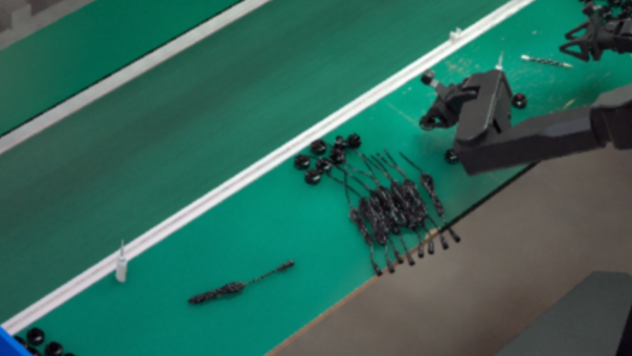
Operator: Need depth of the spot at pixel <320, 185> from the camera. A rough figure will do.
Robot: Around 4.5 meters
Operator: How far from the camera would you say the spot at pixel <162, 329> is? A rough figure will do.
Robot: Around 4.1 meters
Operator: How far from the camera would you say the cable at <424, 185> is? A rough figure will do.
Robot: Around 4.5 meters
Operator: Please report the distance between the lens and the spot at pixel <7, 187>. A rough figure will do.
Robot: Around 4.4 meters
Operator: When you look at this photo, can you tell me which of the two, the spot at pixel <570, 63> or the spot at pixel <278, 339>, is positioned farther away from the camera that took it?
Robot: The spot at pixel <570, 63>
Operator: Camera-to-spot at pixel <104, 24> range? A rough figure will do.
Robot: Around 4.8 meters
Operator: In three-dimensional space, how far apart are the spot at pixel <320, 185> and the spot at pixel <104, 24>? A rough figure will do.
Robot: Around 0.8 meters
